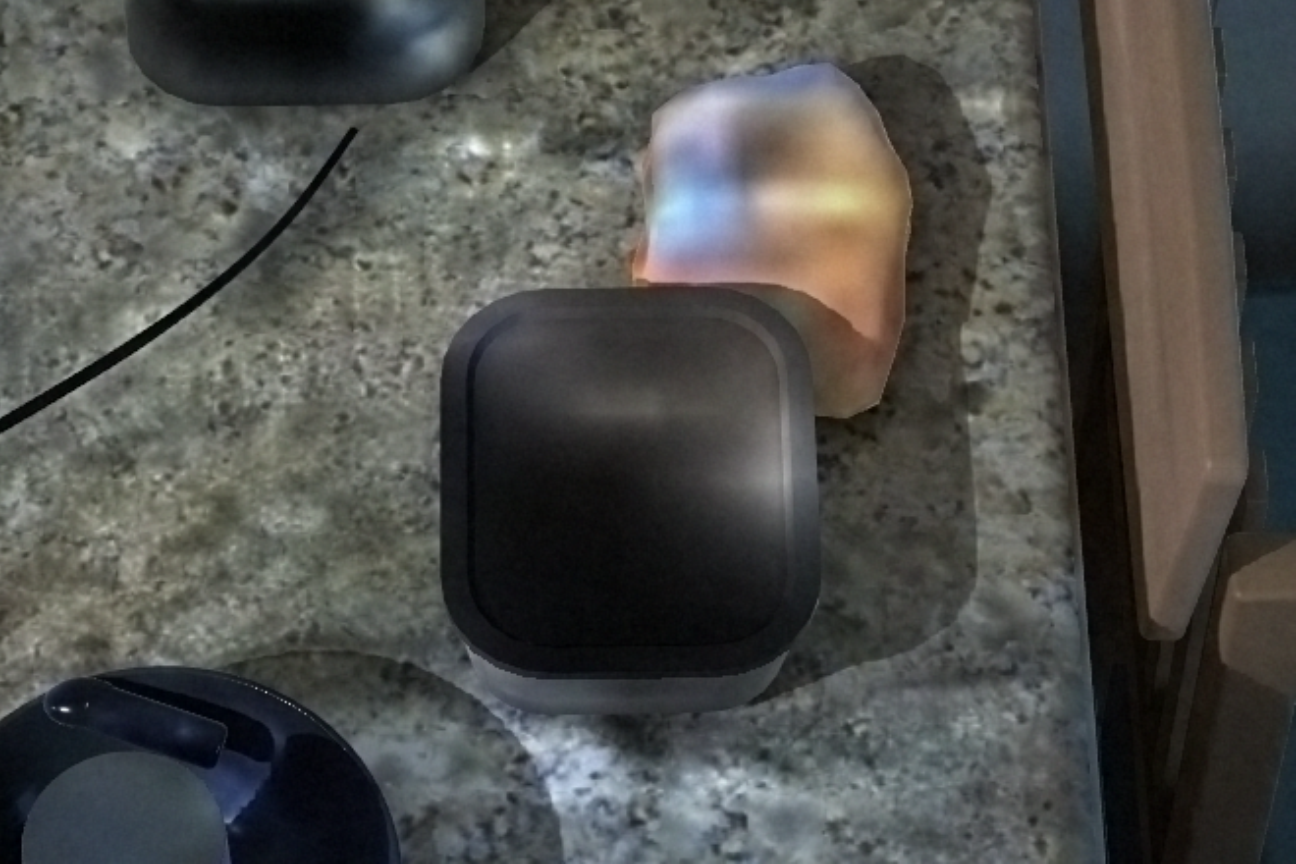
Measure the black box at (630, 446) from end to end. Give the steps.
Physical size ≈ 17.1 cm
Opposite edges: (630, 286), (630, 712)
Size in the image = 712 − 286 = 426 px
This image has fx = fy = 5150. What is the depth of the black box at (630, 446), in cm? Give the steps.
Distance = focal length × physical size / size in the image = 5150 × 17.1 / 426 = 206.7 cm
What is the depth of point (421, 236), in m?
2.12
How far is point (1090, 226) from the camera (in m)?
2.71
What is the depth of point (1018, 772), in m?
1.98
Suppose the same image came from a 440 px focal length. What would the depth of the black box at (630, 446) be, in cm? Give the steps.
Distance = focal length × physical size / size in the image = 440 × 17.1 / 426 = 17.7 cm
